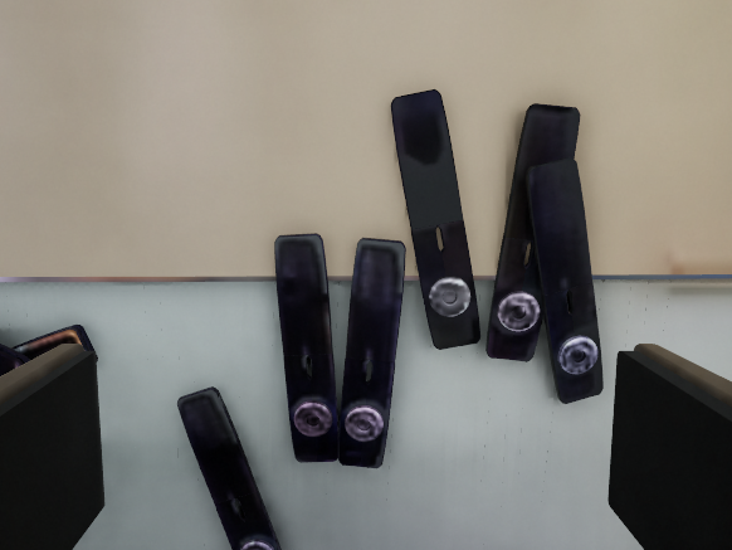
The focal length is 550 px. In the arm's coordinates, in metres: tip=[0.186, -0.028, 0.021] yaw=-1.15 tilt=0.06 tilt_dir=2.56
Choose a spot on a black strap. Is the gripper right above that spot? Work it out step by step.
Black strap: at (249, 530)
Spot straight below the gripper: (367, 285)
Error right in the picture ≈ -0.048 m
Error up in the picture ≈ -0.105 m
Picture right, in the arm's axes = (cos(yaw), sin(yaw)) = (cos(-1.15), sin(-1.15)) = (0.408, -0.913)
Picture up, in the arm's axes = (-sin(yaw), cos(yaw)) = (0.913, 0.408)
Move = error right * picture right + error up * picture up = -0.048 * (0.408, -0.913) + (-0.105) * (0.913, 0.408) = (-0.115, 0.001) m
New position = tip + move = (0.186, -0.028) + (-0.115, 0.001) = (0.071, -0.027) m
Length of the move = sqrt((-0.115)^2 + 0.001^2) = 0.115 m
Lined up (within 0.02 m)? 0.115 >= 0.02, so no
